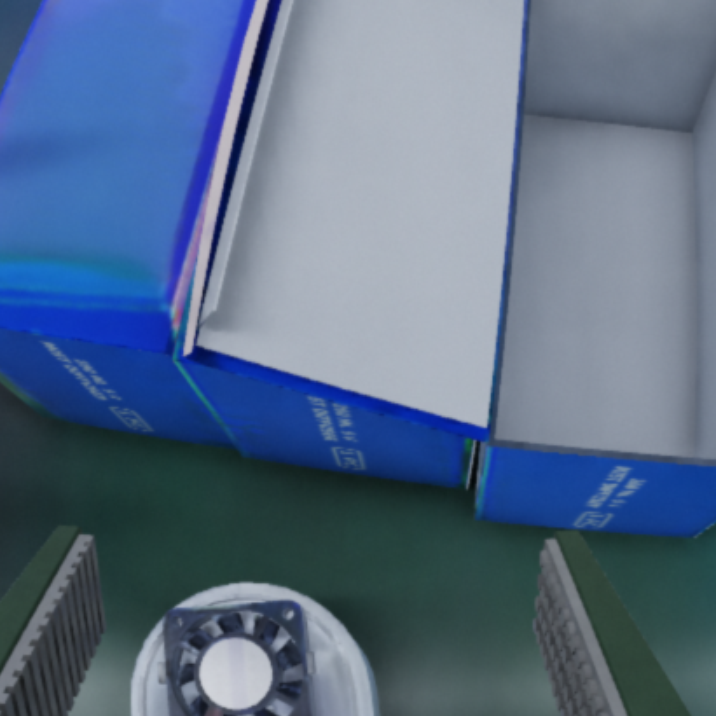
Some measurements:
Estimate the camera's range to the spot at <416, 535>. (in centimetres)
32.6 centimetres
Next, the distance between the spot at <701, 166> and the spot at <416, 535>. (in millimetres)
185 millimetres
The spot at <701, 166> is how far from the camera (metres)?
0.353 metres
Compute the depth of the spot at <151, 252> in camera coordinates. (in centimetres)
25.8 centimetres
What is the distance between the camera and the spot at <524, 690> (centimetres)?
30.3 centimetres
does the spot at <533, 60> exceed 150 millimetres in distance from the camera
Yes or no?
yes
